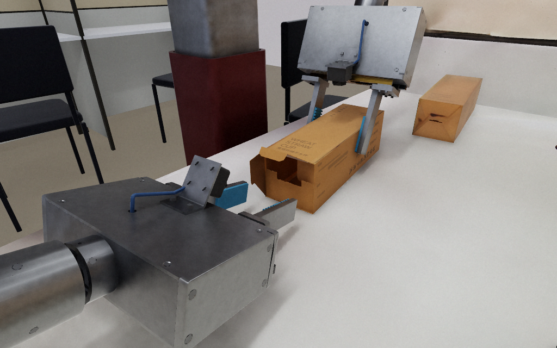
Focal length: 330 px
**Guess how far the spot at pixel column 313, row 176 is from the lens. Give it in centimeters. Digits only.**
35.0

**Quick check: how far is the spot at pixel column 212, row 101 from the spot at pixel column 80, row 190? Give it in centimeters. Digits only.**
36.9

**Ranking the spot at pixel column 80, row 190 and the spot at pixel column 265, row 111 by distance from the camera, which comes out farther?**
spot at pixel column 265, row 111

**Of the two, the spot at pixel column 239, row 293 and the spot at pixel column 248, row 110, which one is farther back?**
spot at pixel column 248, row 110

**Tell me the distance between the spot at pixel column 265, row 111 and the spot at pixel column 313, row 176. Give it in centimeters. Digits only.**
36.2

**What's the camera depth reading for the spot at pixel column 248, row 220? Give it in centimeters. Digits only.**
23.6

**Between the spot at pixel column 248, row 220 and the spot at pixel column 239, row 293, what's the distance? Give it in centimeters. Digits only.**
5.3

